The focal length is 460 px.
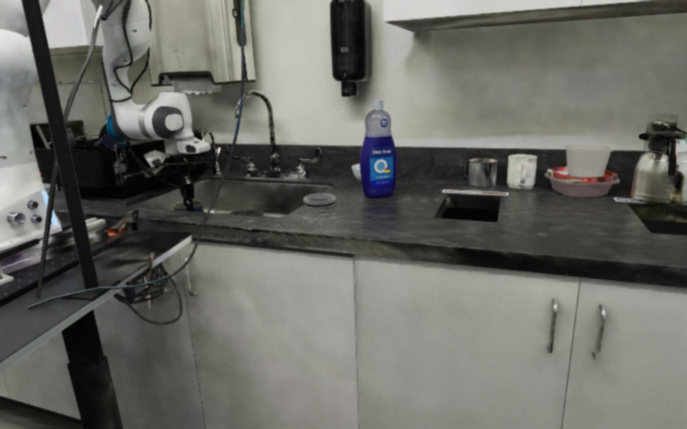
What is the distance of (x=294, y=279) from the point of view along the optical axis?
108.1 centimetres

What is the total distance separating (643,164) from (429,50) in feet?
2.198

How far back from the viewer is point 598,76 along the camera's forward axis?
4.158 feet

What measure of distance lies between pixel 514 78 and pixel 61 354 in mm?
1673

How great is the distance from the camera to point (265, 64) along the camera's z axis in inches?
63.02

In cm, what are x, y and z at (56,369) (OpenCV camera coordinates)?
(-95.8, 51.9, 152.1)

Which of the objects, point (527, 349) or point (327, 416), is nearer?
point (527, 349)

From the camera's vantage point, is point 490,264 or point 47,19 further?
point 47,19

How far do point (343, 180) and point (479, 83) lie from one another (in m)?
0.524

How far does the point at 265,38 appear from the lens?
1.573 meters

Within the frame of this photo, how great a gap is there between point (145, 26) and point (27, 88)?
39.6 cm

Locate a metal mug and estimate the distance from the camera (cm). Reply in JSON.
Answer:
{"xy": [481, 165], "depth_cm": 133.7}

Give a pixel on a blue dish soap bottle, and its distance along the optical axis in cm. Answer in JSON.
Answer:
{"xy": [377, 159], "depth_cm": 125.2}

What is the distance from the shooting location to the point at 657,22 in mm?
1188

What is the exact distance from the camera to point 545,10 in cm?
100.8

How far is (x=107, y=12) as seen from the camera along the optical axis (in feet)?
3.111

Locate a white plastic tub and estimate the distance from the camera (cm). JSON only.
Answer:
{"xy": [579, 166], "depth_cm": 120.9}

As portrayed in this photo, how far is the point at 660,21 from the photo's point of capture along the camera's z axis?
1.186 m

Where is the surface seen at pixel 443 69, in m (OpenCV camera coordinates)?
(0.307, -0.448, 1.402)

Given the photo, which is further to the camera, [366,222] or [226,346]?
[226,346]
